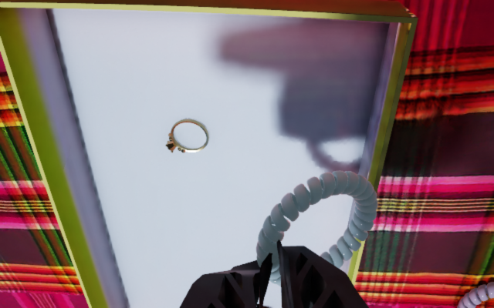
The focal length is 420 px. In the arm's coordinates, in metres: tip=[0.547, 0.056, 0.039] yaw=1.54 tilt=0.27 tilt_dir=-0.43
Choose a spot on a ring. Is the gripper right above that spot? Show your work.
Ring: at (171, 146)
Going straight down, the gripper lands at: (276, 145)
Error right in the image ≈ -0.053 m
Error up in the image ≈ -0.002 m
Image right, in the arm's axes = (cos(yaw), sin(yaw)) = (cos(1.54), sin(1.54)) = (0.031, 1.000)
Image up, in the arm's axes = (-sin(yaw), cos(yaw)) = (-1.000, 0.031)
Move = error right × image right + error up × image up = -0.053 × (0.031, 1.000) + (-0.002) × (-1.000, 0.031) = (0.000, -0.053) m
Goal = tip + move = (0.547, 0.056) + (0.000, -0.053) = (0.547, 0.003) m
Length of the move = √(0.000² + (-0.053)²) = 0.053 m
Lined up (within 0.02 m)? 0.053 ≥ 0.02, so no
